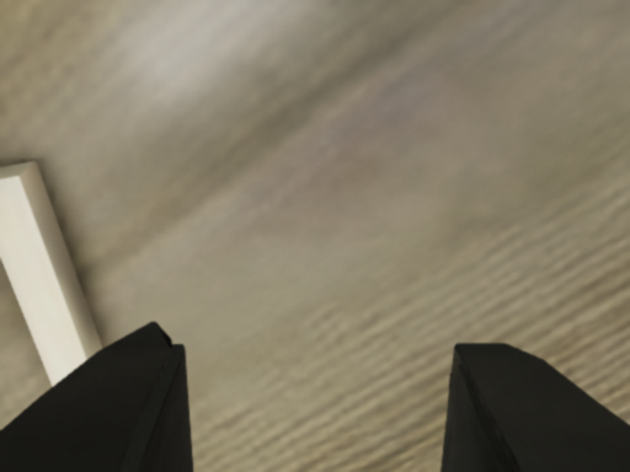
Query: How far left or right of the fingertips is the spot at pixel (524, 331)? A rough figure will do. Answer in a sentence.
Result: It comes to 5cm right.
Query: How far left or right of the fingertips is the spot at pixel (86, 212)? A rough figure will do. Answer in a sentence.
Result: It comes to 5cm left.
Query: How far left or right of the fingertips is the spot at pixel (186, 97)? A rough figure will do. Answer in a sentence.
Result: It comes to 3cm left.
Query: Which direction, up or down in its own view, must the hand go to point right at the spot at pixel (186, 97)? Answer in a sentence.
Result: Go up to aim at the spot at pixel (186, 97).
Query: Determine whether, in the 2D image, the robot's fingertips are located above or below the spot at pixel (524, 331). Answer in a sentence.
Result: In the 2D image, the robot's fingertips are below the spot at pixel (524, 331).
